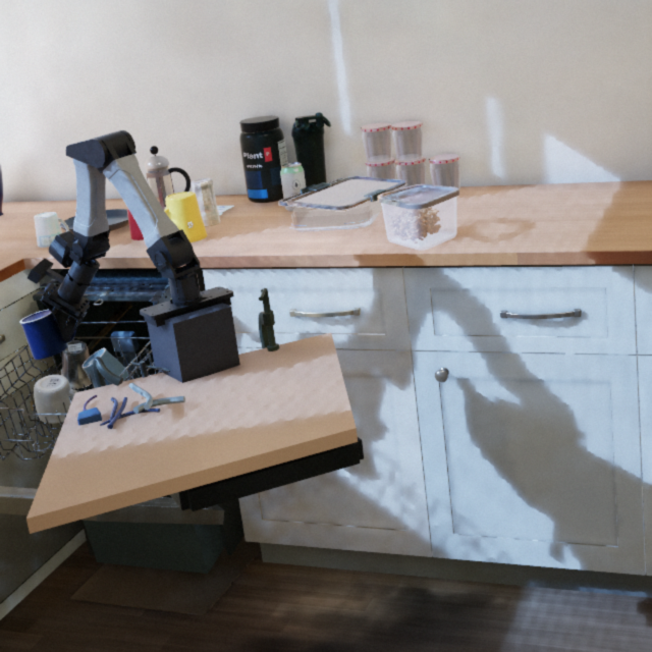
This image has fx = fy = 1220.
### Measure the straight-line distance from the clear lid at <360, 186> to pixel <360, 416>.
0.62 metres

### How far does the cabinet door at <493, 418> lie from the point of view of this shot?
2.92 metres

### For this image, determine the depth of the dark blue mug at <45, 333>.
2.85 metres

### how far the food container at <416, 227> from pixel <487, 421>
0.50 metres

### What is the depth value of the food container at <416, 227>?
2.83 metres

